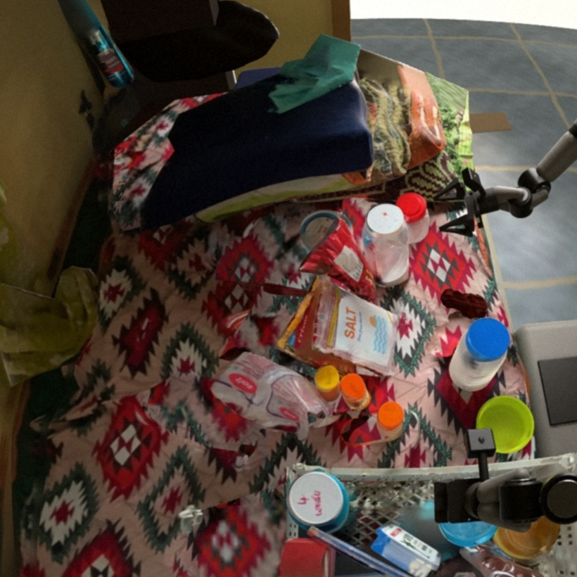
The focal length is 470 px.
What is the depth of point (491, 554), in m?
0.620
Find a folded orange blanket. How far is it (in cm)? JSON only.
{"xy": [424, 141], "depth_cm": 109.5}
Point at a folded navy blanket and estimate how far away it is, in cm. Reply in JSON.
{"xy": [210, 141], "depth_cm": 109.6}
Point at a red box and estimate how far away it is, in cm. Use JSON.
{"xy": [316, 563], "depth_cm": 58.0}
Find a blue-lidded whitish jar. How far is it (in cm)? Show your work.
Position in the image: (468, 373)
Opposite edges: (454, 353), (494, 375)
Span in pixels = sqrt((494 - 454)^2 + (375 - 353)^2) = 46 px
Physical span ≈ 8.8 cm
Depth = focal length * physical span / span in pixels = 470 * 8.8 / 46 = 89.9 cm
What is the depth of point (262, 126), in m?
1.049
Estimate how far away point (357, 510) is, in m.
0.774
